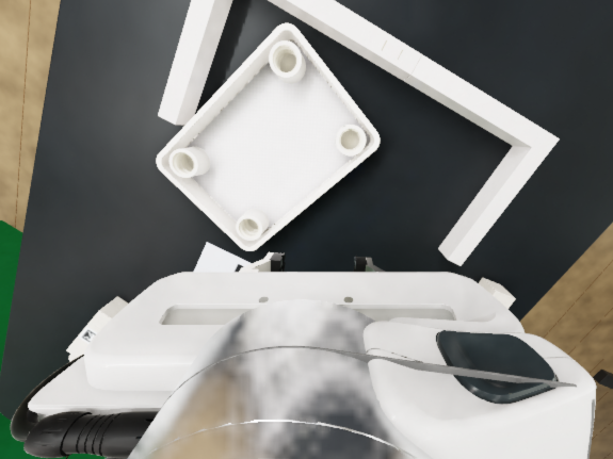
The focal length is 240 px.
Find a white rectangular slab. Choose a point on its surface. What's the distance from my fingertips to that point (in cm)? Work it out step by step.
Where the fingertips would meet: pixel (318, 267), depth ~ 21.2 cm
White rectangular slab: pixel (280, 105), depth ~ 26.7 cm
Ahead = object depth - fingertip depth = 26.7 - 21.2 = 5.5 cm
Right of the fingertips ~ -4.5 cm
Down from the fingertips ~ -16.4 cm
Distance = sqrt(ahead**2 + right**2 + down**2) = sqrt(5.5**2 + (-4.5)**2 + (-16.4)**2) = 17.9 cm
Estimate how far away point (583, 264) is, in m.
1.133
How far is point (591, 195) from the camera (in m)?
0.295
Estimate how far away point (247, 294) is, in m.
0.132
